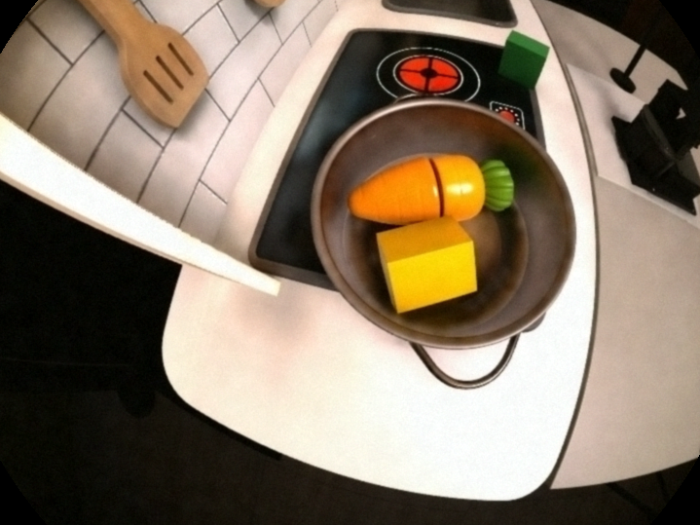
Tell me which of the wooden slotted spatula @ [155, 74] and the spot at pixel [276, 506] is more distant from the lens. Answer: The spot at pixel [276, 506], I'd say.
What distance separates the orange toy carrot @ [383, 198] from the camera? Answer: It's roughly 13.3 centimeters from the lens.
I'm trying to figure out if the yellow block @ [422, 257] or the green block @ [530, 56] is closer to the camera. Which? Answer: The yellow block is closest.
Is the spot at pixel [167, 389] at less than 200 centimeters from the camera? Answer yes or no. Answer: Yes
How far is it from the spot at pixel [226, 102] over to the spot at pixel [324, 88]? Answer: Straight line: 9.0 centimeters.
is the spot at pixel [226, 102] closer than 30 centimeters to the camera
Answer yes or no. Answer: Yes
The spot at pixel [269, 387] and the spot at pixel [324, 88]: which is further from the camera? Answer: That's the spot at pixel [324, 88].
